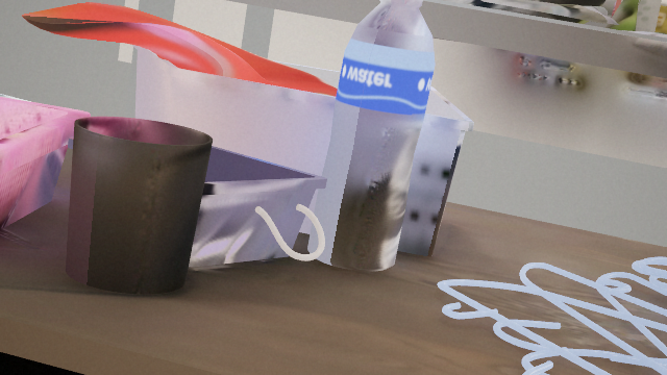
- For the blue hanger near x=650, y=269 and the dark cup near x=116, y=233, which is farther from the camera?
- That would be the blue hanger.
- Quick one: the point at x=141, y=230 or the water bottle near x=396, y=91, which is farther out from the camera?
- Probably the water bottle near x=396, y=91.
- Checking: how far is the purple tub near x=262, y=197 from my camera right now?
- That's 824 millimeters.
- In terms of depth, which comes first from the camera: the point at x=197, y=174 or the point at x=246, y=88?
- I'd say the point at x=197, y=174.
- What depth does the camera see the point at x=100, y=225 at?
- About 714 millimeters from the camera.
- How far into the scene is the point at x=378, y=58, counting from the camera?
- It's roughly 829 millimeters from the lens.
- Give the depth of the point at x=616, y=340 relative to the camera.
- 750 millimeters.
